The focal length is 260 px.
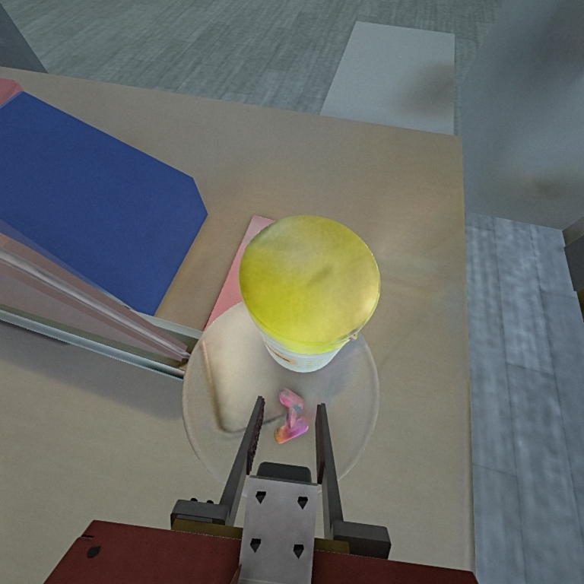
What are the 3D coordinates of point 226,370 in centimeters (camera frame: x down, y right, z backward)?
(7.4, -6.1, -24.1)

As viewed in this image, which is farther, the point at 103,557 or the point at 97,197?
the point at 97,197

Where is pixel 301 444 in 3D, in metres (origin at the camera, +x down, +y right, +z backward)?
(0.129, 0.008, -0.215)

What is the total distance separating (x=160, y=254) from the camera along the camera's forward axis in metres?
0.407

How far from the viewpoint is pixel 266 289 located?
0.465ft

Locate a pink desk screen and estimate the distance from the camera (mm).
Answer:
[32, 290], 141 mm

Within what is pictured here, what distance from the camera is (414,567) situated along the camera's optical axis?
104 mm

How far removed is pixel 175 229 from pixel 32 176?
0.697 feet

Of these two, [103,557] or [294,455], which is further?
[294,455]

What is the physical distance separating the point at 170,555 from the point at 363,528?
83 millimetres

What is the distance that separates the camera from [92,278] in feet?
0.973

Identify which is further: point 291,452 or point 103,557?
point 291,452

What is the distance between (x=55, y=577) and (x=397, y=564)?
0.129 metres

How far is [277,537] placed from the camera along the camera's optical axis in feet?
0.315

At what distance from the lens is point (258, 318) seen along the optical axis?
0.445 ft

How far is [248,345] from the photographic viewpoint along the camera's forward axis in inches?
9.89

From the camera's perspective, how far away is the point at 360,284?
14.1cm

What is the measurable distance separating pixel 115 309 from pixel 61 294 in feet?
0.118
